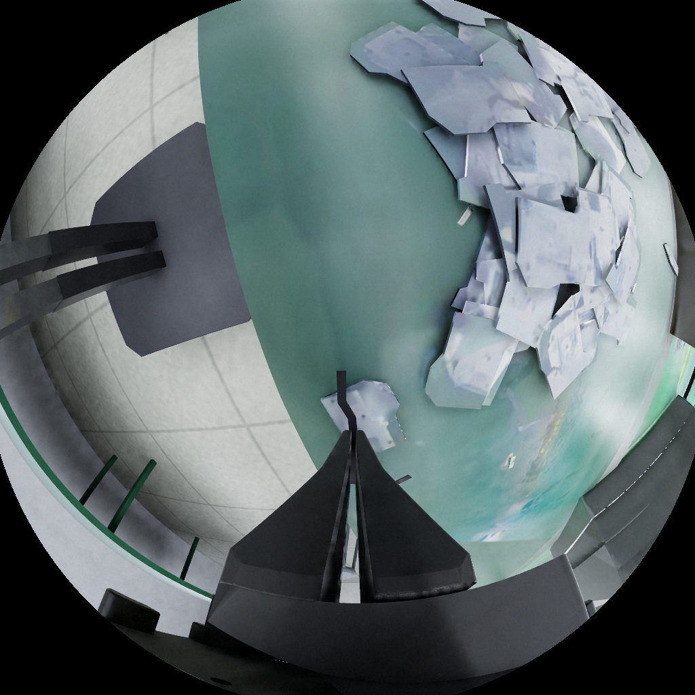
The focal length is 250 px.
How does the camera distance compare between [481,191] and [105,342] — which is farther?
[105,342]

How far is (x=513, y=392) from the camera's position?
12.4 cm

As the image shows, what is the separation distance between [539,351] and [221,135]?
18.0 centimetres

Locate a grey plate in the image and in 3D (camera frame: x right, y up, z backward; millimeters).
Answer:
[558,353], at (111, -3, -99)

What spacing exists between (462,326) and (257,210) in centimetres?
9.9

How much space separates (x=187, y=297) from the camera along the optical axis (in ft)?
1.946

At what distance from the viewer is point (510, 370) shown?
0.388 feet

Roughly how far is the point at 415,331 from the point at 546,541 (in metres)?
0.563

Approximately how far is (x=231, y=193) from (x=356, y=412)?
0.395 feet

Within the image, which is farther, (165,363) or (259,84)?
(165,363)

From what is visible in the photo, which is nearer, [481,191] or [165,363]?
[481,191]

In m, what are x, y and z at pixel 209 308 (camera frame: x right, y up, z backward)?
(-0.377, 0.106, -0.607)

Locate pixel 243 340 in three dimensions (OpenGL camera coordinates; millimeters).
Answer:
(-402, 28, -916)

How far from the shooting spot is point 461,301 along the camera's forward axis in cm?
10.1

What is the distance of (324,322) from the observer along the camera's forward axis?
4.28 inches

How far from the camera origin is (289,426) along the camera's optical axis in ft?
3.569

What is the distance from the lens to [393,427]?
0.130 metres

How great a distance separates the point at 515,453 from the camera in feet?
0.485
